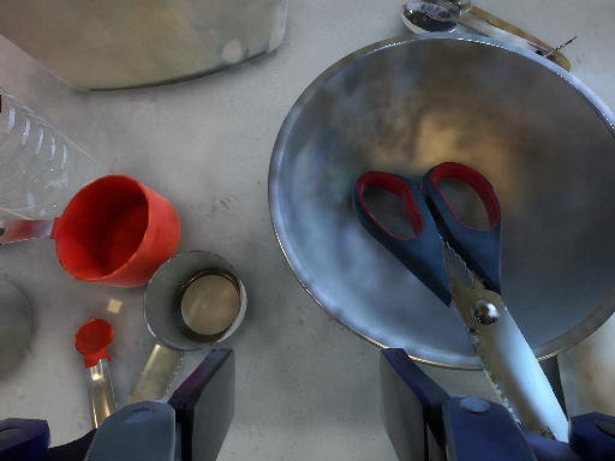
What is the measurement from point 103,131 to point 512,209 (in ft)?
1.071

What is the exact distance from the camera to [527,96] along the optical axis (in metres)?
0.219

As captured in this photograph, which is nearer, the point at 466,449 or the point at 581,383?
the point at 466,449

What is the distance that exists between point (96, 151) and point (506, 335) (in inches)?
12.46

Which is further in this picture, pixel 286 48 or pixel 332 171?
pixel 286 48

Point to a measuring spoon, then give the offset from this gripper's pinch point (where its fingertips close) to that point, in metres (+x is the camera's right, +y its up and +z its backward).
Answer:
[94,334], offset (-0.147, -0.025, -0.131)

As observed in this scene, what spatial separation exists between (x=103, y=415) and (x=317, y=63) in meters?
0.310

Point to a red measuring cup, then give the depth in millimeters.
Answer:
[113,226], 261 millimeters

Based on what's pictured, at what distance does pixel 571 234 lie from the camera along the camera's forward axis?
0.677ft

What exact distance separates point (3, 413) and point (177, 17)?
29.2 centimetres

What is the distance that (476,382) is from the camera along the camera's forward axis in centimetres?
22.2

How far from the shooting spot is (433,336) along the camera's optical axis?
19.1 cm

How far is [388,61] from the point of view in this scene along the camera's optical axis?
0.222 metres

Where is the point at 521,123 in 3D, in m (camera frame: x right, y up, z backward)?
(0.142, 0.071, -0.229)

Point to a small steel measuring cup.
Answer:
(191, 297)

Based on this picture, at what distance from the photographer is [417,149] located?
0.263 m

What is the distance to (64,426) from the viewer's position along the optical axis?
22.5 cm

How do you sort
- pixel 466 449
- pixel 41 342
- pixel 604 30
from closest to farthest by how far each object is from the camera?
1. pixel 466 449
2. pixel 41 342
3. pixel 604 30

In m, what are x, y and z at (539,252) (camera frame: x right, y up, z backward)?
(0.146, -0.014, -0.217)

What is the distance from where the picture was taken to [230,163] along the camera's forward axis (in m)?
0.278
